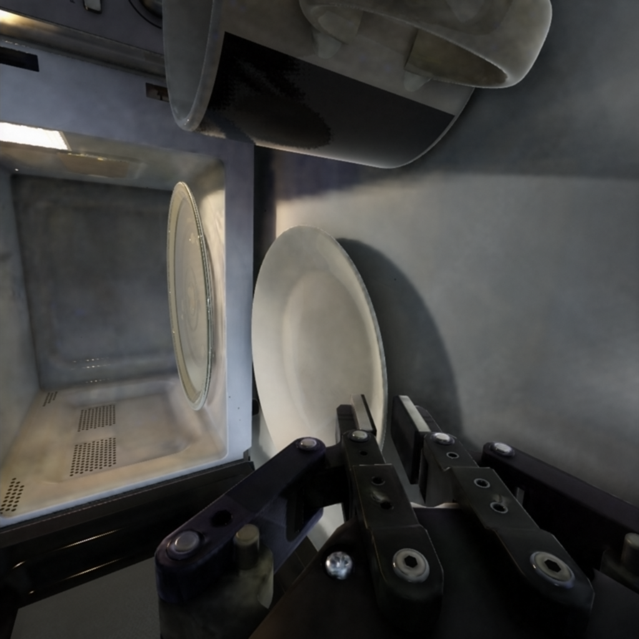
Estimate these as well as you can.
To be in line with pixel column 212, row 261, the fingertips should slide 13.6 cm to the left.
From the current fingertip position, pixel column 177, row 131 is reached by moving 13.7 cm to the left, 17.1 cm up and 13.4 cm forward.
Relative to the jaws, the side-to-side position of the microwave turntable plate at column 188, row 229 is 17.6 cm to the left.
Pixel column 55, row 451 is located 36.9 cm from the end effector's fingertips.
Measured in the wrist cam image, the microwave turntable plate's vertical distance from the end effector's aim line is 10.7 cm up.
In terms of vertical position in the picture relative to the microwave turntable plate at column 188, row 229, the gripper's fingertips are further down.
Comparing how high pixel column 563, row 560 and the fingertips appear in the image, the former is lower.
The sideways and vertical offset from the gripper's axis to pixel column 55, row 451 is 30.1 cm to the left and 12.4 cm down.
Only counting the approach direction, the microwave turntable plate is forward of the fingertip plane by 25.2 cm.
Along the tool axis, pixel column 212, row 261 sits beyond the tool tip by 20.1 cm.
